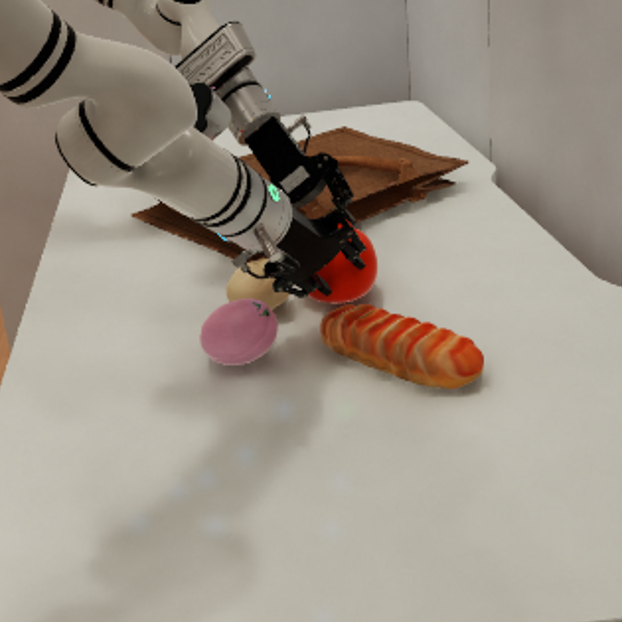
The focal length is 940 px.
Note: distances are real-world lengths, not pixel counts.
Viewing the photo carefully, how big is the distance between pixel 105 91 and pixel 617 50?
0.541m

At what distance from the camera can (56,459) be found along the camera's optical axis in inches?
28.57

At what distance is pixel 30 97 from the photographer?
21.09 inches

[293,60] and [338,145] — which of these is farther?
[293,60]

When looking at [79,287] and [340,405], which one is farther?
[79,287]

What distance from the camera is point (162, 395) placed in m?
0.801

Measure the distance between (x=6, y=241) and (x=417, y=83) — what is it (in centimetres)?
81.2

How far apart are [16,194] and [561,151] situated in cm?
103.1

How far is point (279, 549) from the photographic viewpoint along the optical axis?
0.621 metres

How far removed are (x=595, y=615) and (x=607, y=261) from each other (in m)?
0.504

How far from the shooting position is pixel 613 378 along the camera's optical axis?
0.784 metres

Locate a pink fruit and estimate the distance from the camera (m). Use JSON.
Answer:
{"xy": [233, 320], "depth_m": 0.810}

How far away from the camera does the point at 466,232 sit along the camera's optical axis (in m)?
1.082

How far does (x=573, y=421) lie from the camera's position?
73.3 cm

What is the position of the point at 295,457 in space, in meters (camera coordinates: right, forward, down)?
(-0.013, 0.711, 0.107)

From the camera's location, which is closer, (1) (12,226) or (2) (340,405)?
(2) (340,405)

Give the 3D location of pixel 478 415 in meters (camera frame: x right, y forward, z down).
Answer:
(0.126, 0.747, 0.078)

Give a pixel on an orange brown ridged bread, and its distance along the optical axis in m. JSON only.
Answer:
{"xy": [429, 352], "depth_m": 0.781}

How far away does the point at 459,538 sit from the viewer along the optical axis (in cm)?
62.4
